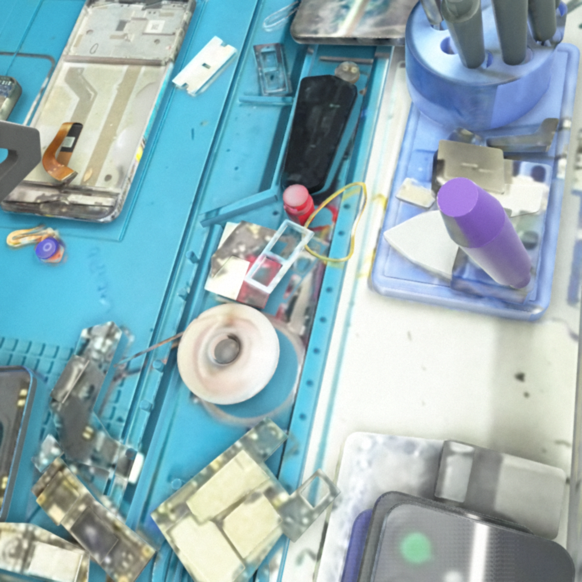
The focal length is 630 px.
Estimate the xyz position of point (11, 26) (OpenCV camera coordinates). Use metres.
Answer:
(-0.191, -0.181, 0.429)

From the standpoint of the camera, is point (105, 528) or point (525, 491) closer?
point (525, 491)

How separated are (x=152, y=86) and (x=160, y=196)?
0.249 feet

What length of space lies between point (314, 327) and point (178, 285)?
0.079 meters

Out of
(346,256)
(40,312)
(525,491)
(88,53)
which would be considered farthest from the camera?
(88,53)

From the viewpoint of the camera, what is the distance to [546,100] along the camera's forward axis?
319 millimetres

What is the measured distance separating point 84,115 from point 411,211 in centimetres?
20.6

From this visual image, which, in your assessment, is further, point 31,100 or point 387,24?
point 31,100

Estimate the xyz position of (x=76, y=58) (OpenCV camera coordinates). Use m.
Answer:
(-0.134, -0.145, 0.392)

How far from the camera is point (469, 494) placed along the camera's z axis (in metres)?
0.247

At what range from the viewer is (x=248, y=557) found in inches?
9.94

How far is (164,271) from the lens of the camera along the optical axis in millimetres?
330

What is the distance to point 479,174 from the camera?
0.287m

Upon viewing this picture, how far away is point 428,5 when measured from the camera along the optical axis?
11.56 inches

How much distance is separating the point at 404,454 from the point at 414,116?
173 millimetres

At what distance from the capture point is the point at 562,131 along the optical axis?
30.9 centimetres

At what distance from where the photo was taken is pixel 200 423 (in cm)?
29.3

